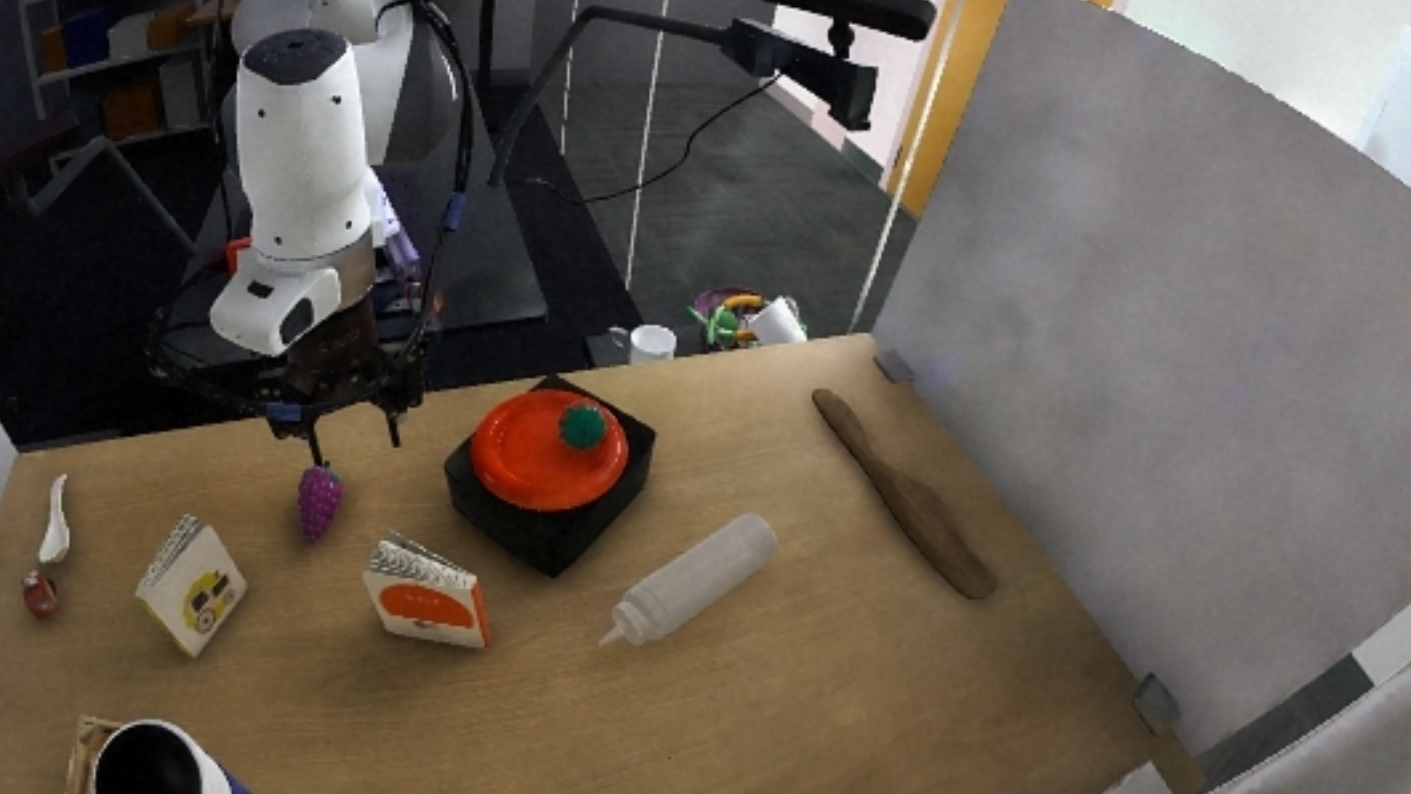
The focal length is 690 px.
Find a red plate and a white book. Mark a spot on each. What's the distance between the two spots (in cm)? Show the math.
Red plate: pixel (499, 456), depth: about 60.1 cm
White book: pixel (187, 614), depth: about 41.7 cm
Offset across the image: about 26.9 cm
Depth offset = 60.1 - 41.7 = 18.4 cm
Straight-line distance = sqrt(offset across the image^2 + depth offset^2) = sqrt(26.9^2 + 18.4^2) = 32.6 cm
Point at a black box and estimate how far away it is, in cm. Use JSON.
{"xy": [536, 534], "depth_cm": 55.3}
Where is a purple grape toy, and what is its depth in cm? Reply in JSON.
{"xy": [320, 494], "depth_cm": 55.5}
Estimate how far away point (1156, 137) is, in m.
0.568
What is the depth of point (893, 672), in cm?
58.5
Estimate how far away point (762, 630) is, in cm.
59.8
